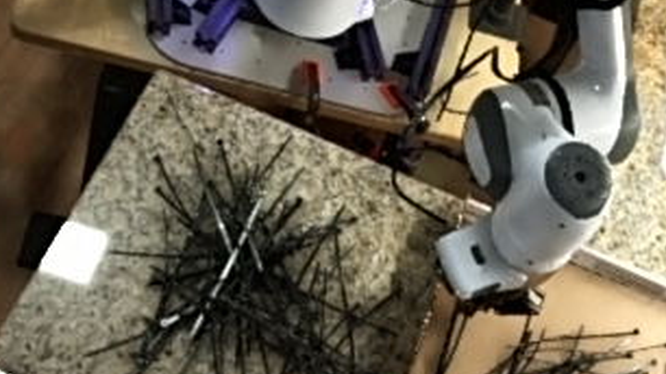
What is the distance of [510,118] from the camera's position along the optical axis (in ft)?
3.632

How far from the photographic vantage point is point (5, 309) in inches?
86.23

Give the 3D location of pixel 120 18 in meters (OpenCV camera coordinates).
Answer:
(-0.279, -0.224, 1.614)

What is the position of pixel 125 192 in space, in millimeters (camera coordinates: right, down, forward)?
(-233, 6, 1380)

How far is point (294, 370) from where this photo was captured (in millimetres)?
1307

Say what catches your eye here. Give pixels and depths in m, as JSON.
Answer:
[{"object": "black plastic straps", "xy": [240, 246], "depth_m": 1.344}]

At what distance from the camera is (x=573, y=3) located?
112.0 centimetres

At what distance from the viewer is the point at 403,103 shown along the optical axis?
1619mm

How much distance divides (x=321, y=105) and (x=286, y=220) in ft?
0.915

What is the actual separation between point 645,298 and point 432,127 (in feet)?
1.260

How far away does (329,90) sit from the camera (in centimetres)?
162.6

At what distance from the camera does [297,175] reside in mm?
1440

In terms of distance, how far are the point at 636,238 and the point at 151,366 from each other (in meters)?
0.642

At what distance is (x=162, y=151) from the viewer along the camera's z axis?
1420 mm
